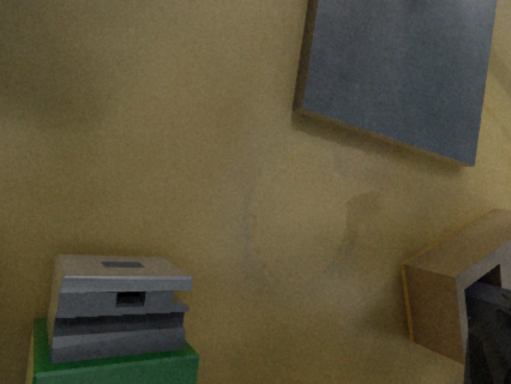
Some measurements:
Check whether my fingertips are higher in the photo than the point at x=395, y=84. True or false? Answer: False.
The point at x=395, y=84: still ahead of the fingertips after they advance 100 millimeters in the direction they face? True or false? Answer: True.
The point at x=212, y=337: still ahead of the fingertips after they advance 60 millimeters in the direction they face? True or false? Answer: True.
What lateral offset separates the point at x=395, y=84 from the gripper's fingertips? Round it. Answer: For the fingers to line up with the point at x=395, y=84, the hand should shift 13 centimeters to the right.
